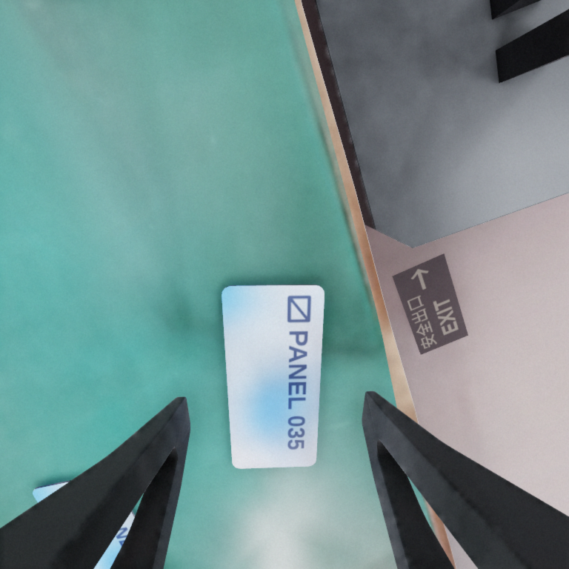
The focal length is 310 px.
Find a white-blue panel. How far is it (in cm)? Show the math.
Pixel: (264, 361)
Edges: (226, 377), (320, 375)
Apparent size = sqrt((320 - 226)^2 + (377 - 375)^2) = 94 px
Actual size ≈ 3.6 cm
Distance = focal length * actual size / apparent size = 310 * 3.6 / 94 = 11.9 cm
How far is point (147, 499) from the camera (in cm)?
8.3
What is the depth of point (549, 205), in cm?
84.9
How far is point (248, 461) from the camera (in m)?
0.134
